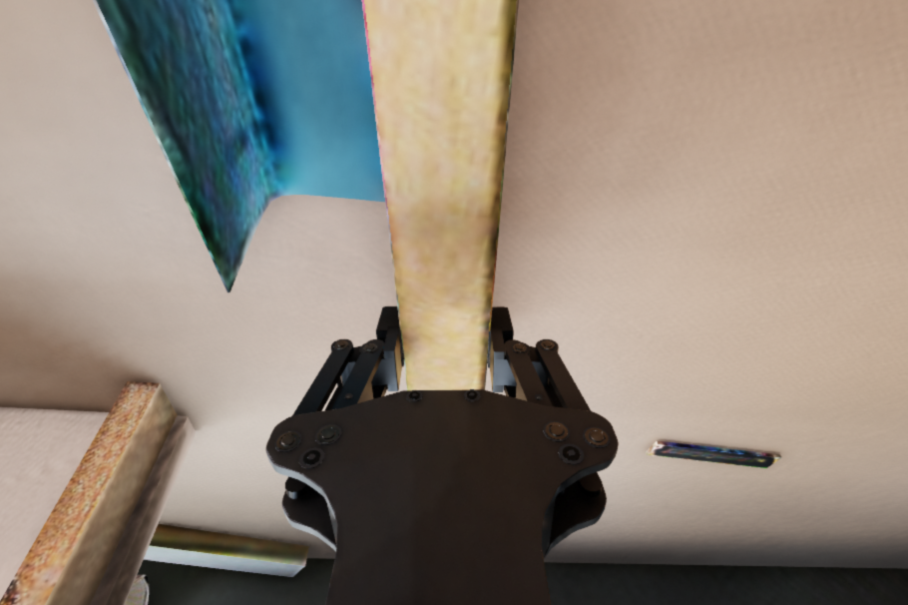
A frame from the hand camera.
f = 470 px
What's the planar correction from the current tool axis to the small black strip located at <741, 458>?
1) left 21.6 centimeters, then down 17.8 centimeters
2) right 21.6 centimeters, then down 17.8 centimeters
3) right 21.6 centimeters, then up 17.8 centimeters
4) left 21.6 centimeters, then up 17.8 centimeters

2

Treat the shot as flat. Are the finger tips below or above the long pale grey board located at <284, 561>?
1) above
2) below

1

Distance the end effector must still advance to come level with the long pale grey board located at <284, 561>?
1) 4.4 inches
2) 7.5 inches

1

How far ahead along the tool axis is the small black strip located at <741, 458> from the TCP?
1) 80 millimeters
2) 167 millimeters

1

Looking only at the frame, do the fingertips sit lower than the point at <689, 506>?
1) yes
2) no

2

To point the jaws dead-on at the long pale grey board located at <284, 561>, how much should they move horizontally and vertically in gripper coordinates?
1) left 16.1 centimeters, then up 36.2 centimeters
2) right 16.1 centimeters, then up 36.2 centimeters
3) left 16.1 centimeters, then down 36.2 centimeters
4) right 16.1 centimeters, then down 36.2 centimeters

3

